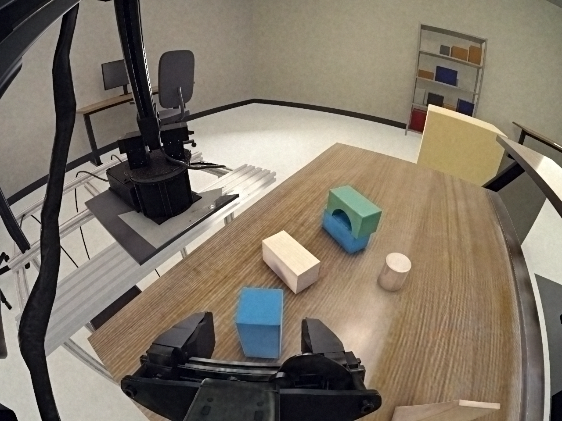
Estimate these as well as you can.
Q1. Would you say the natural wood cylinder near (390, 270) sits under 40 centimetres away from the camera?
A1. yes

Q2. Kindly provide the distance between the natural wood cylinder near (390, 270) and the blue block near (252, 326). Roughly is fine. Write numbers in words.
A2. fifteen centimetres

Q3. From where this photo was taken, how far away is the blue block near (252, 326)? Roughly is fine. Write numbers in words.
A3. fourteen centimetres

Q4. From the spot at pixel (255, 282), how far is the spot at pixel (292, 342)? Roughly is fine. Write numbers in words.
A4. eight centimetres

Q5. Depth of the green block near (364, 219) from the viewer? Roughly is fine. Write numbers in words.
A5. twenty-four centimetres

